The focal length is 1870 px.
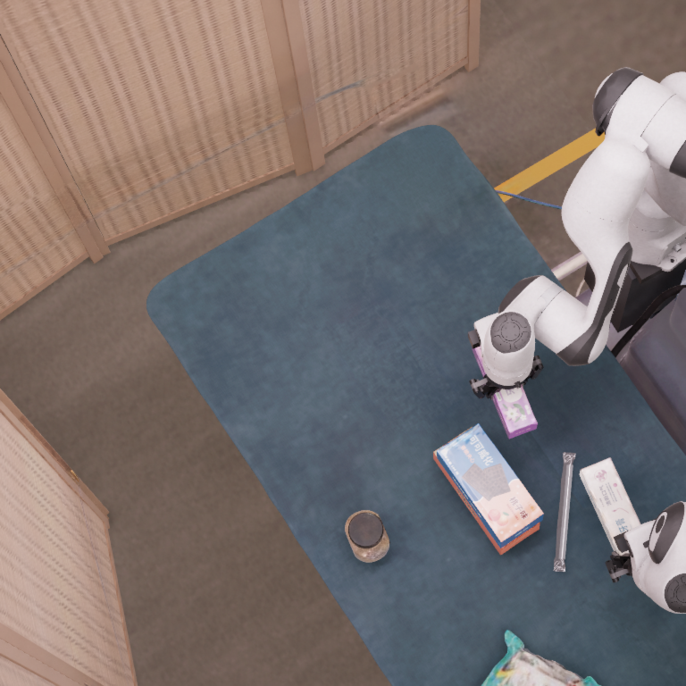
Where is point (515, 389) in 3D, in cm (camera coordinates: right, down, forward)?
(31.7, 8.4, 343.2)

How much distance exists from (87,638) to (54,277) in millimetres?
1085

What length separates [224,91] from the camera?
4.022m

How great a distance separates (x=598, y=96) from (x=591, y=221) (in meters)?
0.204

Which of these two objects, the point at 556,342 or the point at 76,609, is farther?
the point at 76,609

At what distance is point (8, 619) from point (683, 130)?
1.309m

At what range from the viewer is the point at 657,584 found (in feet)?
10.096

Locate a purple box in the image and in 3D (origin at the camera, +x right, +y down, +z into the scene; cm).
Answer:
[519,414], at (32.2, 13.1, 341.7)

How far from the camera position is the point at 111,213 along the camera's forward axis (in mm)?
4342

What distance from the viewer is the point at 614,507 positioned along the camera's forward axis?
133.48 inches

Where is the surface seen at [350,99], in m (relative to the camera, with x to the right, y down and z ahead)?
(0.018, -0.569, 4.368)

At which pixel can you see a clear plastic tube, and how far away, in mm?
(561, 522), 3508 mm

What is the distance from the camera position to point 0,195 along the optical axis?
12.990 ft

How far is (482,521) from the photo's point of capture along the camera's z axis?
345.4cm

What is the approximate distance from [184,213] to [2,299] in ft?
1.584

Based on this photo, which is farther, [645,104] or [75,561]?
[75,561]

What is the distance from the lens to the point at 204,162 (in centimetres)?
429.8

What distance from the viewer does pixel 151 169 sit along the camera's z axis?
4.219m

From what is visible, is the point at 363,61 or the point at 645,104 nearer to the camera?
the point at 645,104
